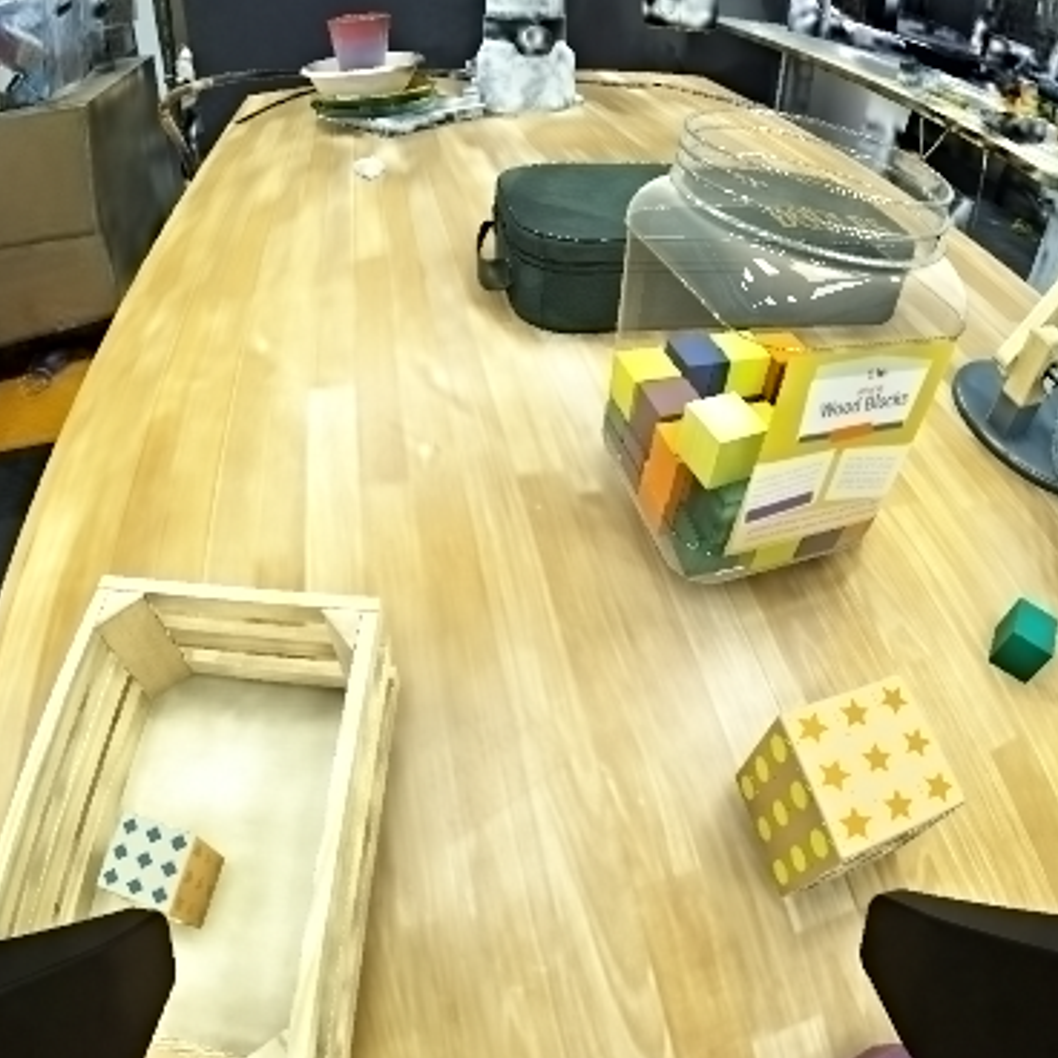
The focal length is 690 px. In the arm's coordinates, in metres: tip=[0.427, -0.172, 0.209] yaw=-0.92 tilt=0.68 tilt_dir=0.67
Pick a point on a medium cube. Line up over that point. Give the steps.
Medium cube: at (829, 780)
Where the gripper would land: (504, 1012)
Offset right in the picture ~ 0.101 m
Offset up in the picture ~ 0.058 m
Picture right, in the arm's axes = (cos(yaw), sin(yaw)) = (cos(-0.92), sin(-0.92)) = (0.606, -0.796)
Picture up, in the arm's axes = (-sin(yaw), cos(yaw)) = (0.796, 0.606)
Move = offset right * picture right + offset up * picture up = 0.101 * (0.606, -0.796) + 0.058 * (0.796, 0.606) = (0.107, -0.045) m
Goal = tip + move = (0.427, -0.172) + (0.107, -0.045) = (0.534, -0.217) m
Length of the move = sqrt(0.107**2 + (-0.045)**2) = 0.116 m
Lined up before moving (within 0.02 m)? 0.116 >= 0.02, so no
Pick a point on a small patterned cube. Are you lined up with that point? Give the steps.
Small patterned cube: at (173, 872)
Where the gripper would land: (504, 1012)
Offset right in the picture ~ -0.105 m
Offset up in the picture ~ 0.035 m
Picture right, in the arm's axes = (cos(yaw), sin(yaw)) = (cos(-0.92), sin(-0.92)) = (0.606, -0.796)
Picture up, in the arm's axes = (-sin(yaw), cos(yaw)) = (0.796, 0.606)
Move = offset right * picture right + offset up * picture up = -0.105 * (0.606, -0.796) + 0.035 * (0.796, 0.606) = (-0.036, 0.105) m
Goal = tip + move = (0.427, -0.172) + (-0.036, 0.105) = (0.391, -0.067) m
Length of the move = sqrt((-0.036)**2 + 0.105**2) = 0.111 m
Lined up (within 0.02 m)? 0.111 >= 0.02, so no
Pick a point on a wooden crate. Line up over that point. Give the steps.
Wooden crate: at (306, 840)
Where the gripper would land: (504, 1012)
Offset right in the picture ~ -0.071 m
Offset up in the picture ~ 0.059 m
Picture right, in the arm's axes = (cos(yaw), sin(yaw)) = (cos(-0.92), sin(-0.92)) = (0.606, -0.796)
Picture up, in the arm's axes = (-sin(yaw), cos(yaw)) = (0.796, 0.606)
Move = offset right * picture right + offset up * picture up = -0.071 * (0.606, -0.796) + 0.059 * (0.796, 0.606) = (0.004, 0.092) m
Goal = tip + move = (0.427, -0.172) + (0.004, 0.092) = (0.431, -0.080) m
Length of the move = sqrt(0.004**2 + 0.092**2) = 0.092 m
Lined up before moving (within 0.02 m)? 0.092 >= 0.02, so no
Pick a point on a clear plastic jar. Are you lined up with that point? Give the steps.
Clear plastic jar: at (794, 280)
Where the gripper would land: (504, 1012)
Offset right in the picture ~ 0.095 m
Offset up in the picture ~ 0.183 m
Picture right, in the arm's axes = (cos(yaw), sin(yaw)) = (cos(-0.92), sin(-0.92)) = (0.606, -0.796)
Picture up, in the arm's axes = (-sin(yaw), cos(yaw)) = (0.796, 0.606)
Move = offset right * picture right + offset up * picture up = 0.095 * (0.606, -0.796) + 0.183 * (0.796, 0.606) = (0.203, 0.035) m
Goal = tip + move = (0.427, -0.172) + (0.203, 0.035) = (0.630, -0.137) m
Length of the move = sqrt(0.203**2 + 0.035**2) = 0.206 m
Lined up (within 0.02 m)? 0.206 >= 0.02, so no
